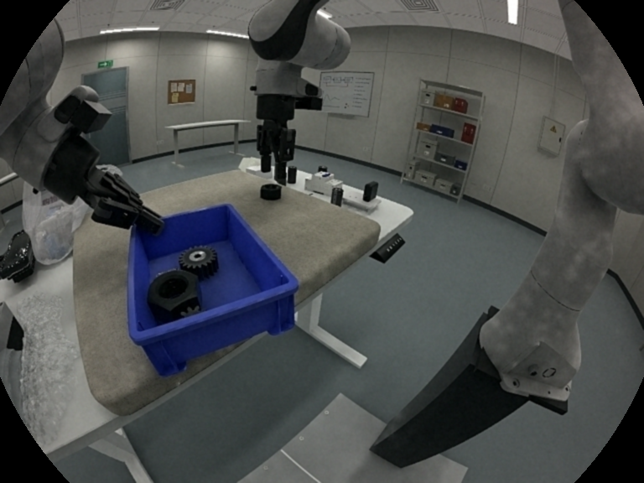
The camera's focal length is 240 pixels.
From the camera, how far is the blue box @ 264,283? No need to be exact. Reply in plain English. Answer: The camera is 26 cm from the blue box @ 264,283.
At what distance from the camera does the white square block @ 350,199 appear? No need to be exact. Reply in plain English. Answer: Around 63 cm.
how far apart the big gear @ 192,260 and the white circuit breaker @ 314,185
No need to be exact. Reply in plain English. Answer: It comes to 50 cm.
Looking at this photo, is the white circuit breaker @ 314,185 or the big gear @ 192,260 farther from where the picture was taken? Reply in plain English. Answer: It would be the white circuit breaker.
